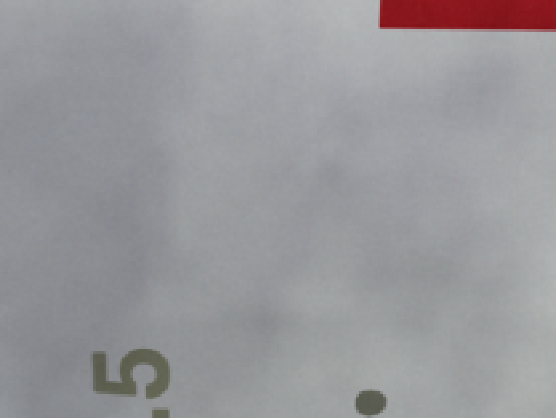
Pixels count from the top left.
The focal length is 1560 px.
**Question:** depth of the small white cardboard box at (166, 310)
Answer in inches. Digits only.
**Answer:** 5.3

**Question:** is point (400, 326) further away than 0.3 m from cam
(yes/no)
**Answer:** no

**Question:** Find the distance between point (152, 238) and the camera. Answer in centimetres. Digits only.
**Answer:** 13.1

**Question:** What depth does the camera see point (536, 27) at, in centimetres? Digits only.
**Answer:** 12.2

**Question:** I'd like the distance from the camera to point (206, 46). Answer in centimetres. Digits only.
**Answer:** 12.2

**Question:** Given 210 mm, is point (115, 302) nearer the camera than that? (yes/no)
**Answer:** yes

